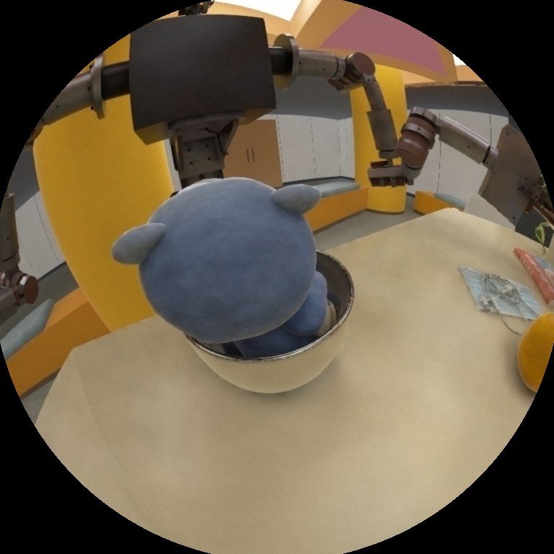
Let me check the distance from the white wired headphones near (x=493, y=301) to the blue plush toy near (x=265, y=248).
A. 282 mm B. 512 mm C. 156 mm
A
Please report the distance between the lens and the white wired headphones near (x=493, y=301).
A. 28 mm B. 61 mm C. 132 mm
C
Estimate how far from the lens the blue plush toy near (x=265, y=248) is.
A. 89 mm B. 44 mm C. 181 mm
B
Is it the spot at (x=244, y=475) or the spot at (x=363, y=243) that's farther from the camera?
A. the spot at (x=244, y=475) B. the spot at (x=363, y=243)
B
